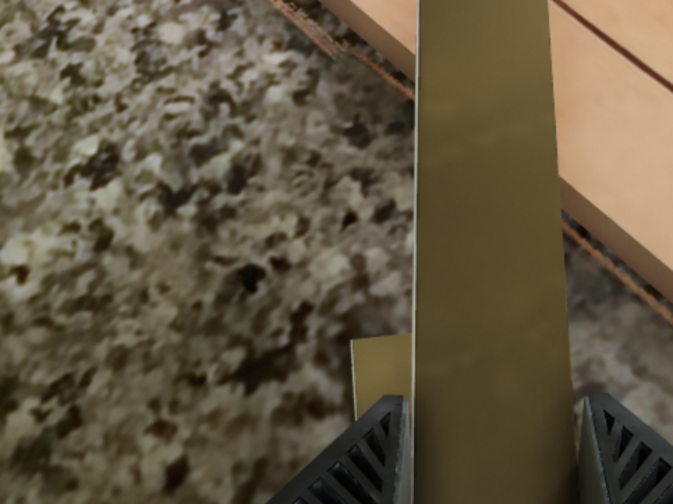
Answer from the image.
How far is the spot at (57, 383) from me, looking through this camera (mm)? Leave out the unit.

210

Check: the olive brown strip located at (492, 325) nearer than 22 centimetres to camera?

yes

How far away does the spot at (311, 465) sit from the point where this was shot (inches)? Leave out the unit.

3.8

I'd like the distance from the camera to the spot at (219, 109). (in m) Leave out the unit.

0.236

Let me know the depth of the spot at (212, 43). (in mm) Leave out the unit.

246

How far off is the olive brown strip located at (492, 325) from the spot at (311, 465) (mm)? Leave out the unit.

37

